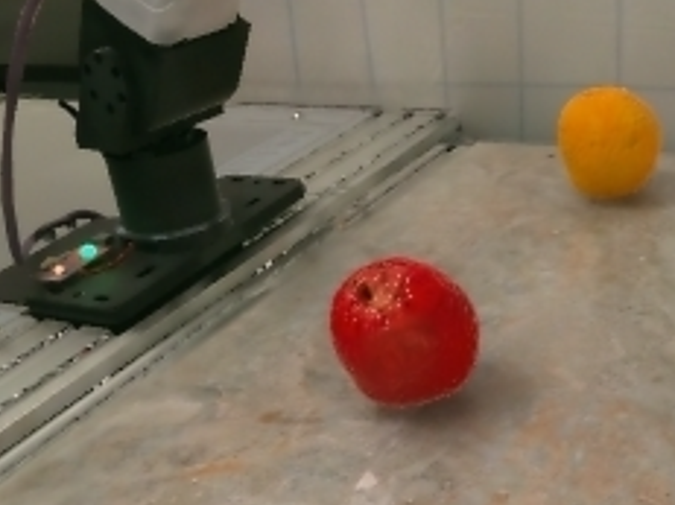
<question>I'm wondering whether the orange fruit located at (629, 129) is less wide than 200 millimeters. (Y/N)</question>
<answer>Y</answer>
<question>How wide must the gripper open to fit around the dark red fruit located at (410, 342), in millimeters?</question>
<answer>62</answer>
